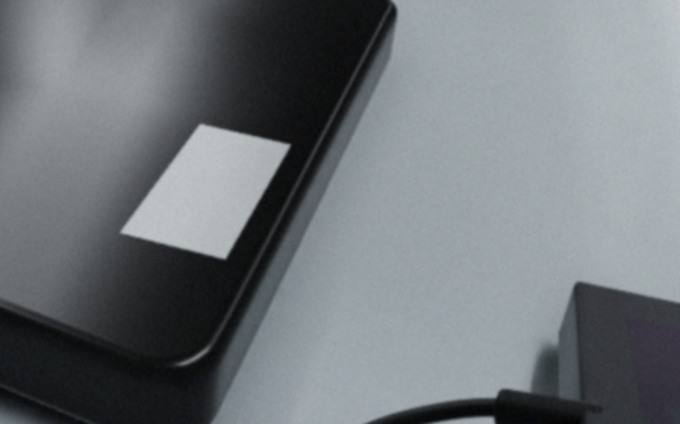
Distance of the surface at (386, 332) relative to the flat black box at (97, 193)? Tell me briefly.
Around 7.1cm, point to point.
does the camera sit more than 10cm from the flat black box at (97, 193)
Yes
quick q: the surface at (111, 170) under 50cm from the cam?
Yes
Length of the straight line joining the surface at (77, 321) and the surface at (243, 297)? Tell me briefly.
roughly 3.4cm
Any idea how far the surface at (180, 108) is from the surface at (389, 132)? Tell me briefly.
That's roughly 7.2cm.
